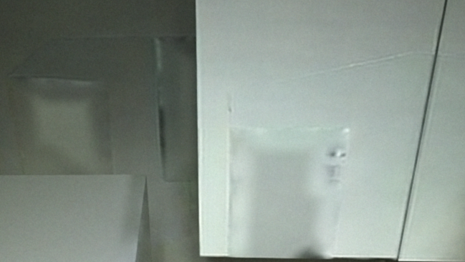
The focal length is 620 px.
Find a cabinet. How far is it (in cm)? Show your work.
Pixel: (351, 72)
Opposite edges: (196, 49), (436, 49)
Size in pixels = 436 - 196 = 240 px
True size ≈ 37.7 cm
Depth = focal length · true size / size in pixels = 620 · 37.7 / 240 = 97.4 cm
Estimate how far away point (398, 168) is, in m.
1.078
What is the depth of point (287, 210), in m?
1.140
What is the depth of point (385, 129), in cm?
104.3
